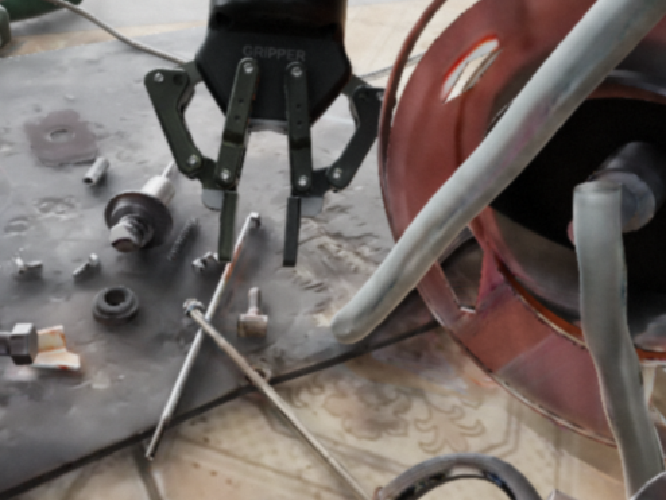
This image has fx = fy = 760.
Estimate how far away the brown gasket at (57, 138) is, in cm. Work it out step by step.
True span ≈ 4.7 cm
Endpoints: (29, 145), (95, 130)
Apparent span = √((95 - 29)² + (145 - 130)²) = 68 px
Distance = focal length × true span / apparent span = 760 × 4.7 / 68 = 52.5 cm
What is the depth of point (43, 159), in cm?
51.3
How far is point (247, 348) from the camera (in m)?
0.407
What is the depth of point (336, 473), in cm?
35.3
